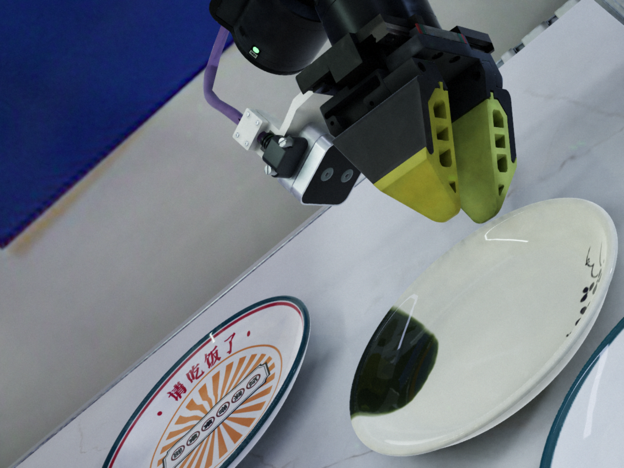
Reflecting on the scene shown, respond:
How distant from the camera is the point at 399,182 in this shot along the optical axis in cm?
54.6

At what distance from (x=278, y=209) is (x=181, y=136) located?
10.0 cm

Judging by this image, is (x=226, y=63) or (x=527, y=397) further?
(x=226, y=63)

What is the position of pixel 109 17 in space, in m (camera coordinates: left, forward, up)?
(0.155, 0.856, 0.165)

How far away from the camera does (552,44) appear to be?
0.749 meters

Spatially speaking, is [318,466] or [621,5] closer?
[318,466]

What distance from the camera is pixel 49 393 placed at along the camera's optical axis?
0.994 metres

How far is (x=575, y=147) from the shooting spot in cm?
61.5

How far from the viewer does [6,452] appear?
1020 mm

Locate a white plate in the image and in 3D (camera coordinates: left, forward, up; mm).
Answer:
(227, 418), at (50, 670, -110)

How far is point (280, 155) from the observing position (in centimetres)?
61.3

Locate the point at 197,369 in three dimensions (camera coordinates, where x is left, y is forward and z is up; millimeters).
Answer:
(77, 749, -90)

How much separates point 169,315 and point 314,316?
0.939 ft

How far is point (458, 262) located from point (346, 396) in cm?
9.4

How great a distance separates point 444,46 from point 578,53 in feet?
0.573

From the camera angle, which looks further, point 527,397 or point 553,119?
point 553,119

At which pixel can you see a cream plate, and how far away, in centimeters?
[483, 373], 50.5 centimeters

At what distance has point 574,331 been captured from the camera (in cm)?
44.7

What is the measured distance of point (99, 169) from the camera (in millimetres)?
907
